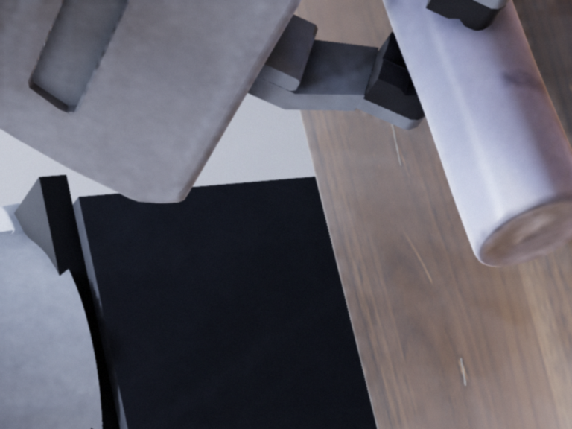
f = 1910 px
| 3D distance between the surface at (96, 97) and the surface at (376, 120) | 11.9 cm |
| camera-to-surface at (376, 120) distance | 61.2 cm |
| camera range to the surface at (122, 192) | 55.6 cm |
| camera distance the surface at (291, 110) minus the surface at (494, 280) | 103.9 cm |
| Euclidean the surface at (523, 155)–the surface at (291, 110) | 113.2 cm |
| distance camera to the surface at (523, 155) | 46.6 cm |
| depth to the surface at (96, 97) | 52.5 cm |
